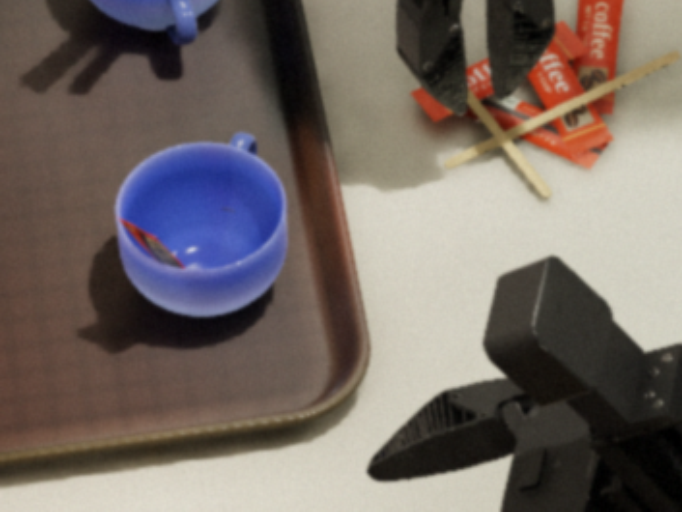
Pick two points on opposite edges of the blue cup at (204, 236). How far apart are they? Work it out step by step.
Real span: about 9.2 cm
Edges: (186, 145), (220, 314)
Span in pixels = sqrt((220 - 186)^2 + (314 - 145)^2) = 172 px
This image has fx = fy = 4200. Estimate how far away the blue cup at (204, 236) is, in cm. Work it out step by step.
Distance = focal length * real span / span in pixels = 4200 * 9.2 / 172 = 224.7 cm
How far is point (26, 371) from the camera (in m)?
2.112
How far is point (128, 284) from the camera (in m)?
2.151
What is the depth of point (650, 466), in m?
1.812
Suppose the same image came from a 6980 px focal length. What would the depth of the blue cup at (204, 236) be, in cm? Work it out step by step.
Distance = focal length * real span / span in pixels = 6980 * 9.2 / 172 = 373.3 cm
